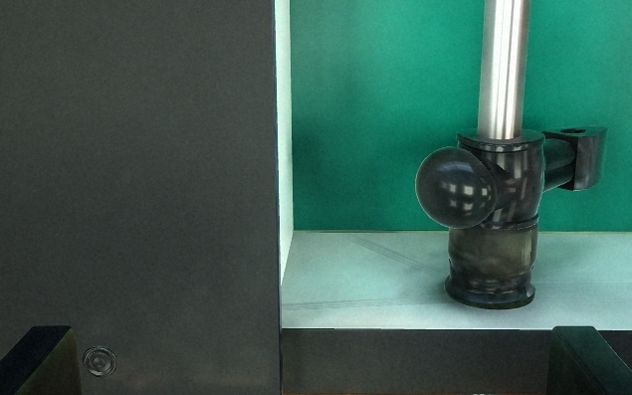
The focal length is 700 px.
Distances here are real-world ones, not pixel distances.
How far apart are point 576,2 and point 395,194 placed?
121 mm

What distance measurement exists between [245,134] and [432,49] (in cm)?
13.8

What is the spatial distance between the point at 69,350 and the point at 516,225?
0.565ft

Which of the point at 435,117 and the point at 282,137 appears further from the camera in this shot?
the point at 435,117

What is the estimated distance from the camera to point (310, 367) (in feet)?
0.812

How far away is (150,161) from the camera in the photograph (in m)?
0.223

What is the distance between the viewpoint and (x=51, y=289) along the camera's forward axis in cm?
23.6

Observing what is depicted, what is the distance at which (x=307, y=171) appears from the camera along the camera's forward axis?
34.1cm

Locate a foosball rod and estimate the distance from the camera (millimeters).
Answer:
(481, 202), 234 millimeters

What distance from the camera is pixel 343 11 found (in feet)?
1.053

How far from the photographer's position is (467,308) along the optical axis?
25.8 centimetres

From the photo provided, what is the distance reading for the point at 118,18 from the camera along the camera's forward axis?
21.2cm

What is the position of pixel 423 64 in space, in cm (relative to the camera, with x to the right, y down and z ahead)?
(5.0, -6.2, 32.6)

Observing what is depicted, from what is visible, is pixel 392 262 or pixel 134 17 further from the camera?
pixel 392 262

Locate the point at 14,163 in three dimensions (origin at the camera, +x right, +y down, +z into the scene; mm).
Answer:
(-95, -11, 225)

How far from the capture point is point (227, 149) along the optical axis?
0.221m

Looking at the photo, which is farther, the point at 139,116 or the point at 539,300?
the point at 539,300

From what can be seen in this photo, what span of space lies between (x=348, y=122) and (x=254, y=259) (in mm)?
123
